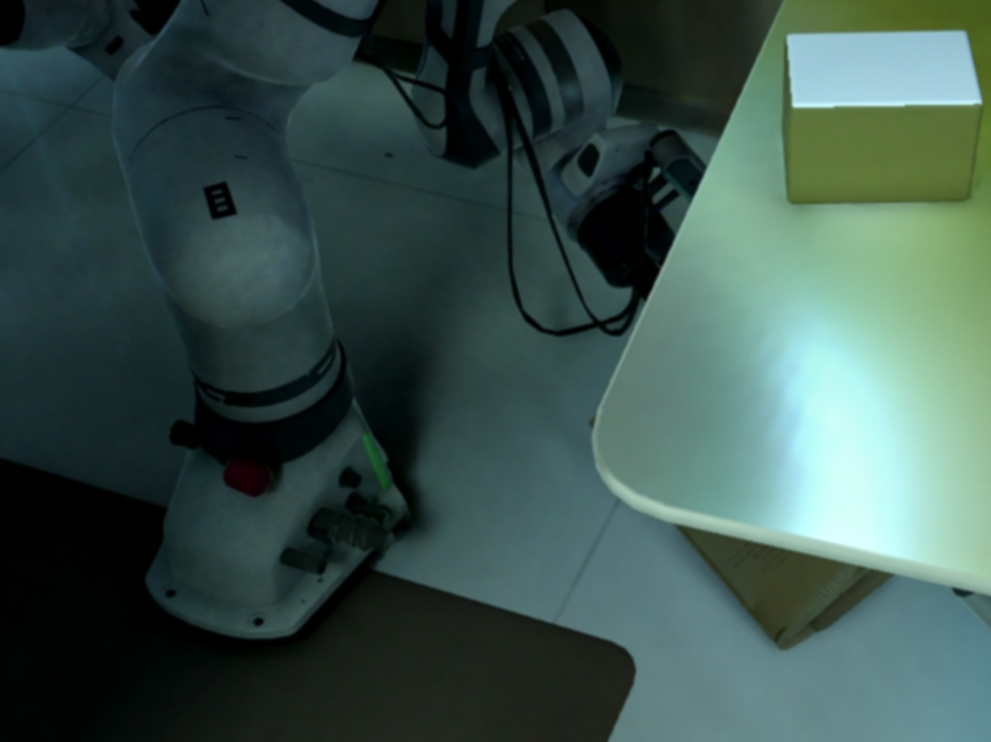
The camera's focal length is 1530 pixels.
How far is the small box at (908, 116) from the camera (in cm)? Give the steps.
Physical size ~ 10.5 cm
Edge pixels: (781, 119), (981, 115)
Apparent size = sqrt((981 - 781)**2 + (119 - 115)**2) = 200 px
Distance from the camera = focal length * physical size / apparent size = 1530 * 10.5 / 200 = 80.3 cm
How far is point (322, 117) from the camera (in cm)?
170.1
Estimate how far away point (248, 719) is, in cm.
116.3
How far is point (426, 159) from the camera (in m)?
1.643
